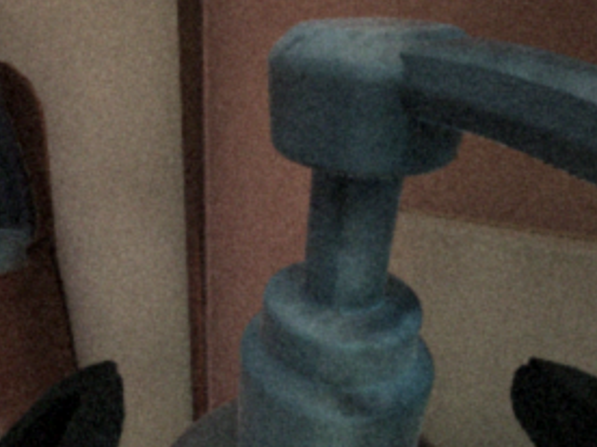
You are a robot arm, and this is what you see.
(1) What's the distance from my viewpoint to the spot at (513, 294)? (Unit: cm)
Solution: about 21.4 centimeters
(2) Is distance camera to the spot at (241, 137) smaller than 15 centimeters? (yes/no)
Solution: no
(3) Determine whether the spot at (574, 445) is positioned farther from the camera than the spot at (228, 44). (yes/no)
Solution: no
